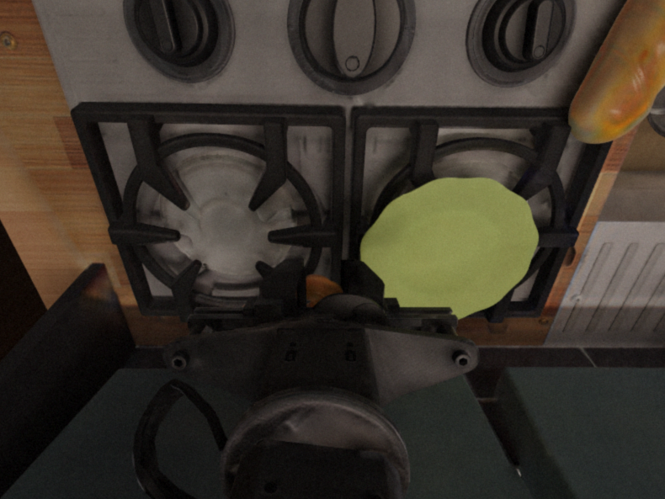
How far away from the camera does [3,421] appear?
177 millimetres

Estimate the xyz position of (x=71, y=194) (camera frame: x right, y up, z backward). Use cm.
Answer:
(-16.1, 3.4, -22.8)

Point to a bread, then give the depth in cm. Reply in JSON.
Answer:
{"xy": [656, 26], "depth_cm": 15.1}

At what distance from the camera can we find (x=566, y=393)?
0.226 metres

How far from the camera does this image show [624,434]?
19.9 centimetres

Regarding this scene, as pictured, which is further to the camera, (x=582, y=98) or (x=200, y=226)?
(x=200, y=226)

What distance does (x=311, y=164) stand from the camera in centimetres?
20.7

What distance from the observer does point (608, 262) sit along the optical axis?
0.260 m

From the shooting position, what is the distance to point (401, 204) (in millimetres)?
188

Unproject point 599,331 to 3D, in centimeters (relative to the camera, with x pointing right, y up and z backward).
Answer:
(21.3, -6.6, -29.6)

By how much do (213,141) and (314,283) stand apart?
0.089m

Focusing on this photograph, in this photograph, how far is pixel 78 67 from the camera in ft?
0.589

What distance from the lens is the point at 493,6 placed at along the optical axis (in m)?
0.164

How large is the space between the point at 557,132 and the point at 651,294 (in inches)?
7.23

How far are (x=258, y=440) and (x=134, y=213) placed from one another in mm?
176

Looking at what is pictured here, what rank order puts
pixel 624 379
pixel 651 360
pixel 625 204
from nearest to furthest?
pixel 624 379, pixel 625 204, pixel 651 360

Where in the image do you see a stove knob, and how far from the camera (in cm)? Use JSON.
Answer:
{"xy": [158, 5], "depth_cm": 14.8}

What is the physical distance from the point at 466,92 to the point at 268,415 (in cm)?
18.1
